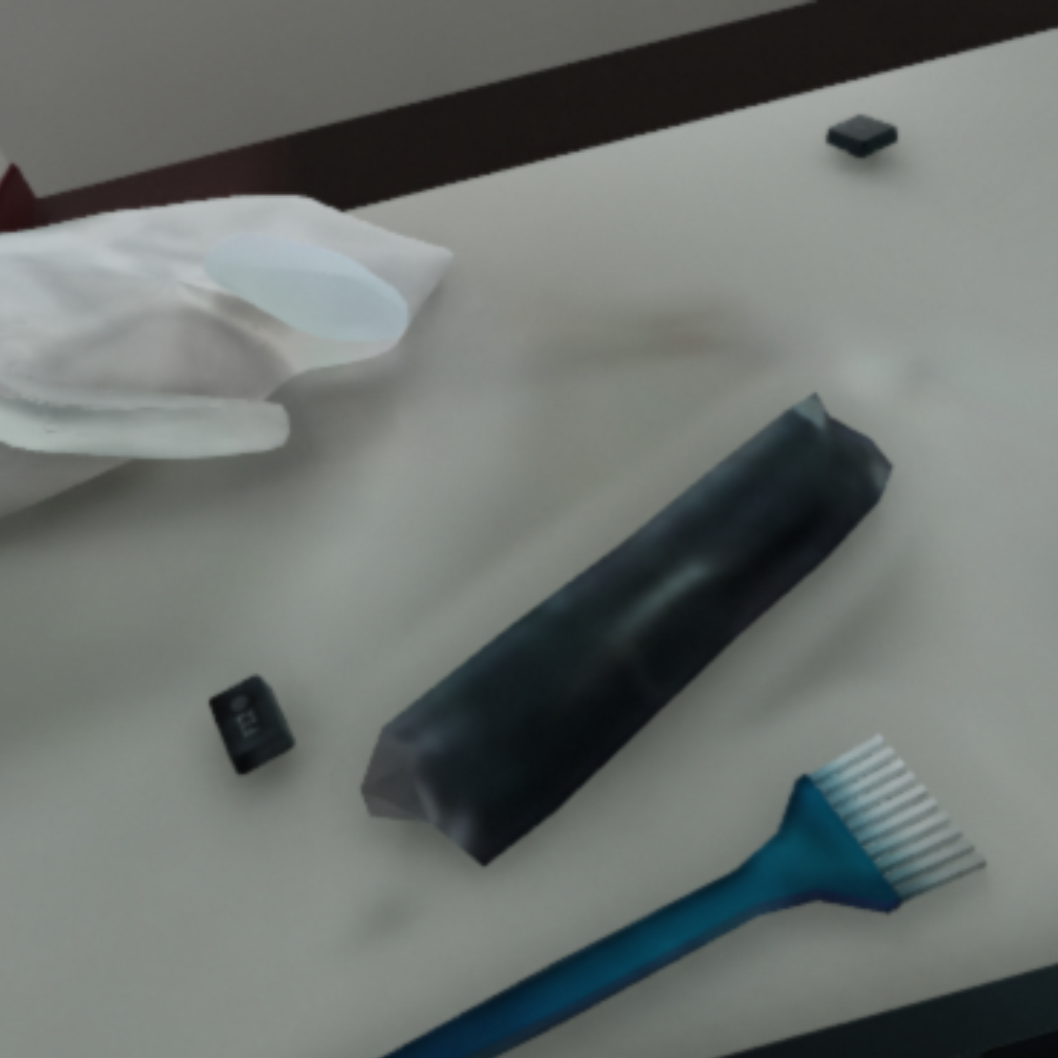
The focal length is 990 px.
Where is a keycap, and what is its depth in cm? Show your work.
Pixel: (878, 136)
Edges: (837, 146), (888, 123)
Apparent size = sqrt((888 - 837)**2 + (146 - 123)**2) = 56 px
True size ~ 1.5 cm
Depth = focal length * true size / apparent size = 990 * 1.5 / 56 = 26.5 cm
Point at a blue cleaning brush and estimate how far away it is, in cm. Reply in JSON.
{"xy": [778, 873], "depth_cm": 13.4}
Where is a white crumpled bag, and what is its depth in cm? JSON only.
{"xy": [268, 273], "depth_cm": 19.7}
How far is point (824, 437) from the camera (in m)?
0.19
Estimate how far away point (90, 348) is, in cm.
21.7
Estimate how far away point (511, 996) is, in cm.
12.8
